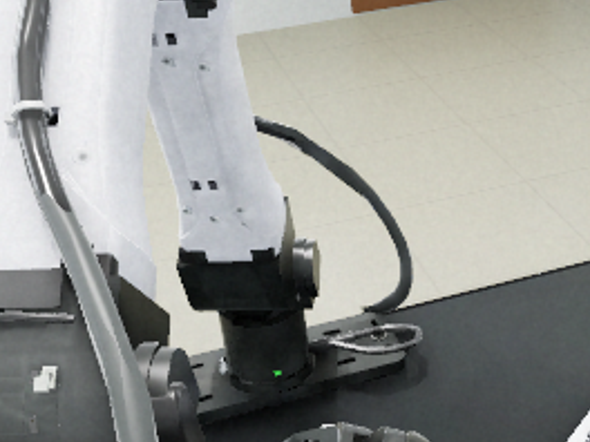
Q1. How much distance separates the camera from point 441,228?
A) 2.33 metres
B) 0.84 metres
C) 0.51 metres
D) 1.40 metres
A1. A)

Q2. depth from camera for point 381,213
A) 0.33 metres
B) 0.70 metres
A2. B)

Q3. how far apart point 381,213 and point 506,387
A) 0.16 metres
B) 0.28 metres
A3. A)

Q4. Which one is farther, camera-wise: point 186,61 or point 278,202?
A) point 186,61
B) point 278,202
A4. B)

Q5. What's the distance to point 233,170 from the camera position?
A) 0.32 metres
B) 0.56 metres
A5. B)

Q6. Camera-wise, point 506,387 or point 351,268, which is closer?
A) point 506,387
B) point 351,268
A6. A)

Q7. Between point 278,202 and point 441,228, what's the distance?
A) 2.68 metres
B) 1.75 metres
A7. B)

